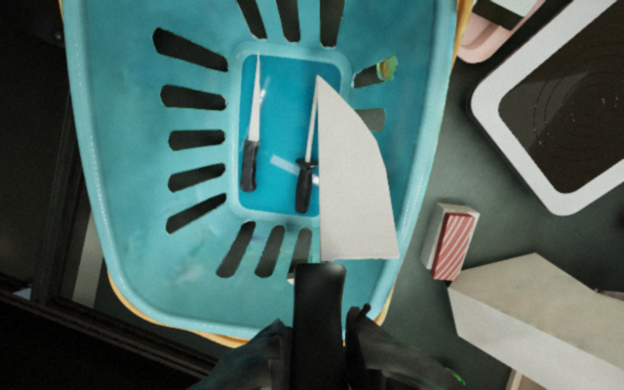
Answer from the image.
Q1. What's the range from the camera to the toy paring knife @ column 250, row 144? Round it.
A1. ~24 centimeters

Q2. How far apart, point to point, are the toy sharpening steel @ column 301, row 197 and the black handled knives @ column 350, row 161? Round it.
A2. ~16 centimeters

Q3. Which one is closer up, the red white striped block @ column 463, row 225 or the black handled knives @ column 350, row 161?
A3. the black handled knives

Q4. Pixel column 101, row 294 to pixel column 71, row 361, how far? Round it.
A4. ~8 centimeters

